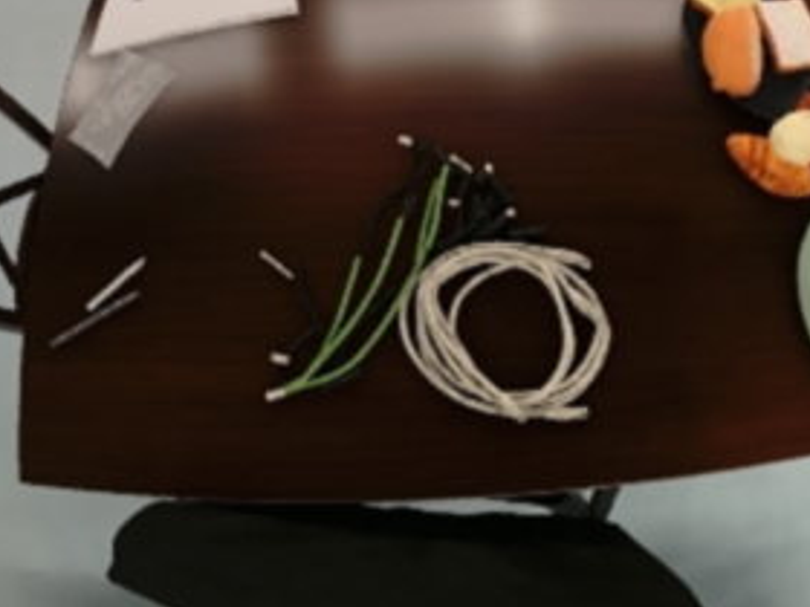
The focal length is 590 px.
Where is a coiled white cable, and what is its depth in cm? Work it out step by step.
Location: (458, 258)
Edges: (399, 332), (609, 332)
Span in the image = 609 - 399 = 210 px
Physical span: about 22.4 cm
Depth = focal length * physical span / span in the image = 590 * 22.4 / 210 = 62.9 cm
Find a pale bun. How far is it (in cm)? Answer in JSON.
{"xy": [805, 137], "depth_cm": 57.2}
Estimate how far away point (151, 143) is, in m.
0.657
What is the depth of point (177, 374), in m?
0.596
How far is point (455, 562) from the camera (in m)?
0.558
